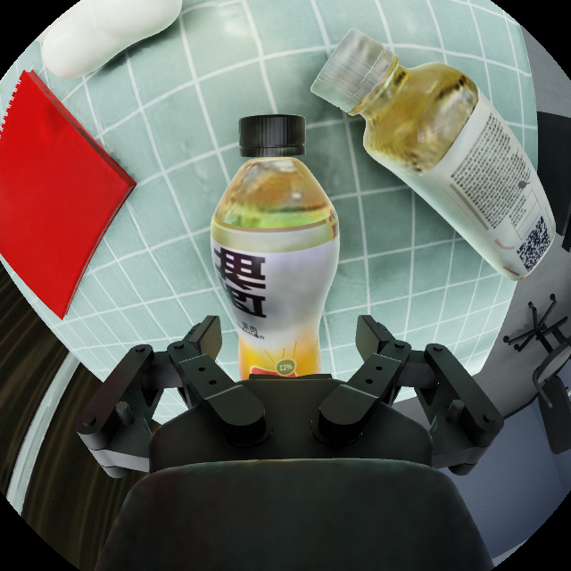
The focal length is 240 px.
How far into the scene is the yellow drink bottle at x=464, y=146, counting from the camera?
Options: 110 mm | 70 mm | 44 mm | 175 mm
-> 70 mm
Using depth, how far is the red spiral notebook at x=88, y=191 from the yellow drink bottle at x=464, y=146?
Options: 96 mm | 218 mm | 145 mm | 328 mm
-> 218 mm
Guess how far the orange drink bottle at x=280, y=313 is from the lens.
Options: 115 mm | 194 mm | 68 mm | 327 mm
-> 115 mm
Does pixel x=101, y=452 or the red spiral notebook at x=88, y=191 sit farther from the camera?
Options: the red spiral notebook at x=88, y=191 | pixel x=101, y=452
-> the red spiral notebook at x=88, y=191
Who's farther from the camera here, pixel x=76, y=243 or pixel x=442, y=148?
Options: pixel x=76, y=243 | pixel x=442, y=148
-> pixel x=76, y=243
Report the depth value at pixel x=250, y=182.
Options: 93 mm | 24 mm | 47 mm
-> 93 mm
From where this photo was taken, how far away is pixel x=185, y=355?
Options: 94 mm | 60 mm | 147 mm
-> 94 mm
